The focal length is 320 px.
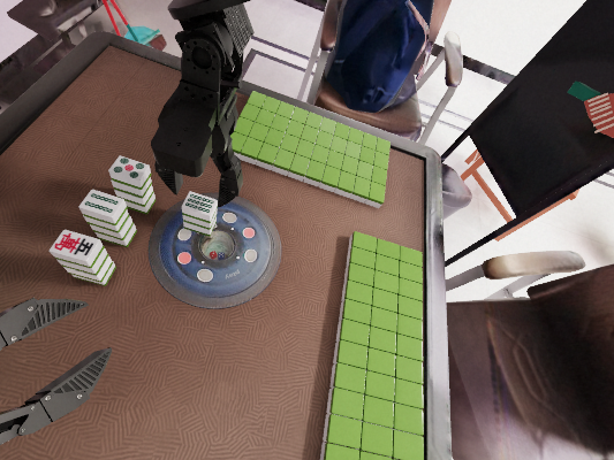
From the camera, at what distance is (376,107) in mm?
1343

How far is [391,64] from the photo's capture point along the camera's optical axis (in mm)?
1308

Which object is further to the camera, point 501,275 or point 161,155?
point 501,275

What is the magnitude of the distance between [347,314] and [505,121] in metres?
1.107

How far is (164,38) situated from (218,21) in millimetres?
2048

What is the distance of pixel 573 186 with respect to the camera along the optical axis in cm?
102.7

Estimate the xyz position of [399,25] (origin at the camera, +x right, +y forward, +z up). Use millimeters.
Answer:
(359, 1288, 807)

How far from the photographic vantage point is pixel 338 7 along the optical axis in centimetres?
130.6

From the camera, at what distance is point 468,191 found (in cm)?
158.3

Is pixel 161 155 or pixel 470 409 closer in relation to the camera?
pixel 161 155

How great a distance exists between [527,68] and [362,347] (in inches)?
46.18

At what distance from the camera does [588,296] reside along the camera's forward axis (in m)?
0.981

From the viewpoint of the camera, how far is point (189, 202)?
20.93 inches

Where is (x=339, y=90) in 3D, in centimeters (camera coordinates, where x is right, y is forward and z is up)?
(12.9, 134.1, 57.8)

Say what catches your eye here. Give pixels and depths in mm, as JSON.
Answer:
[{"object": "black panel", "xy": [548, 113], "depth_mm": 1095}]

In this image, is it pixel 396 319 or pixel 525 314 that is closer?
pixel 396 319

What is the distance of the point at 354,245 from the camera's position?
25.20 inches

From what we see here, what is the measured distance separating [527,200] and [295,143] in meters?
0.929
